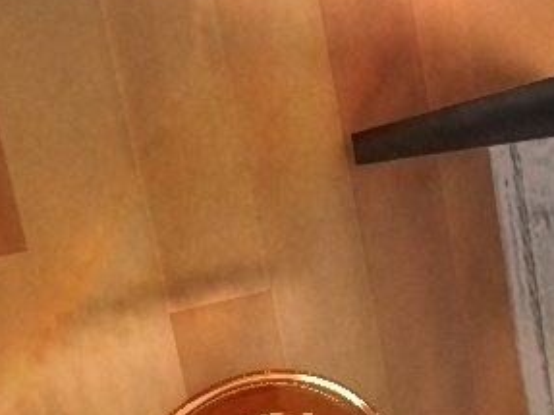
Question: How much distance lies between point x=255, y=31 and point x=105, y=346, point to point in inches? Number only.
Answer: 3.8

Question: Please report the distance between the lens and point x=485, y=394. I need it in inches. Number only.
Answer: 8.1

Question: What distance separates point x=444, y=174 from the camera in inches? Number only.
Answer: 8.0

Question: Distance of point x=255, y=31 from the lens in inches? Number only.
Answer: 7.5

